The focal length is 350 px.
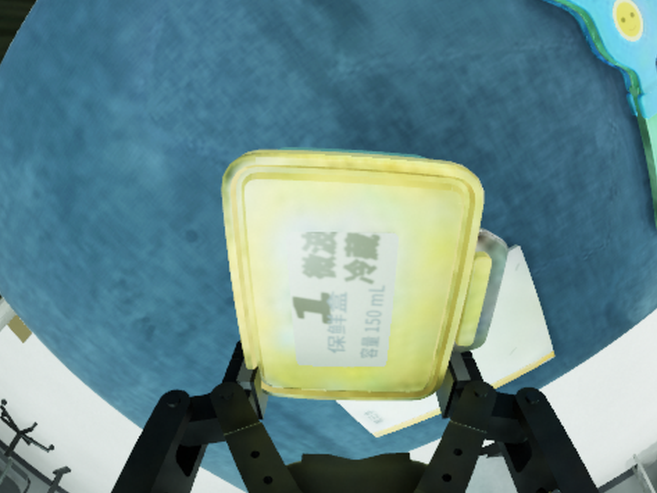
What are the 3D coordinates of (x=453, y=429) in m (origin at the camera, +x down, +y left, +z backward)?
(0.052, -0.035, -0.084)

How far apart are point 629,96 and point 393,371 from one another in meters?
0.263

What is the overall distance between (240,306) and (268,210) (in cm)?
3.4

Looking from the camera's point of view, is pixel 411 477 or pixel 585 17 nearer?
pixel 411 477

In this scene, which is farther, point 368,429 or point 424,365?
point 368,429

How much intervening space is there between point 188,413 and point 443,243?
0.097 meters

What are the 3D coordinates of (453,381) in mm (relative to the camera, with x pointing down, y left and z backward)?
(47, -43, -109)

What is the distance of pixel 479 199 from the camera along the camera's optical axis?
0.089 metres

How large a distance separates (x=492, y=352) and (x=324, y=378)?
225 millimetres

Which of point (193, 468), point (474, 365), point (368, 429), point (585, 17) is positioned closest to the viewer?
point (193, 468)

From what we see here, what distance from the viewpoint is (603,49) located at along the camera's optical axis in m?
0.156

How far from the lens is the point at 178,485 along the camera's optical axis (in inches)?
3.30

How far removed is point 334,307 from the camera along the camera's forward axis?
0.105 metres

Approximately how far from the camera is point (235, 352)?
5.26 inches

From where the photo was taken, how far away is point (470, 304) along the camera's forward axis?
105 mm

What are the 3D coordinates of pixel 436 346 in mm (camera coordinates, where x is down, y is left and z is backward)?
(35, -38, -113)

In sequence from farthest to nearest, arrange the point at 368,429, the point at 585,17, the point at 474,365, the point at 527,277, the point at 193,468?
the point at 368,429
the point at 527,277
the point at 585,17
the point at 474,365
the point at 193,468

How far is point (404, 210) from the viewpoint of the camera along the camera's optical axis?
0.092m

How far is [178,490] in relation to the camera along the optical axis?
0.083 m

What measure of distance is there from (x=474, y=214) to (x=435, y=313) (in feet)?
0.112

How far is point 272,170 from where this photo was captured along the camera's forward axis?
91mm

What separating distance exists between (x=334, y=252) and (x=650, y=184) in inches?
11.62

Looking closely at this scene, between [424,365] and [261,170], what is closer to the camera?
[261,170]
